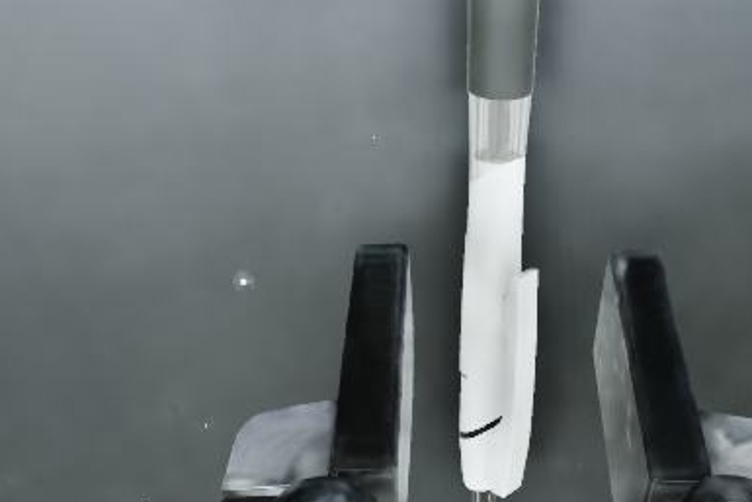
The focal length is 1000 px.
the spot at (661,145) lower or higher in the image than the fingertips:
higher
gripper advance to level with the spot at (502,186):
24 mm
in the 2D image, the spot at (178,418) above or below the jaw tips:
below
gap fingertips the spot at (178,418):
80 mm
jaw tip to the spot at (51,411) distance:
98 mm
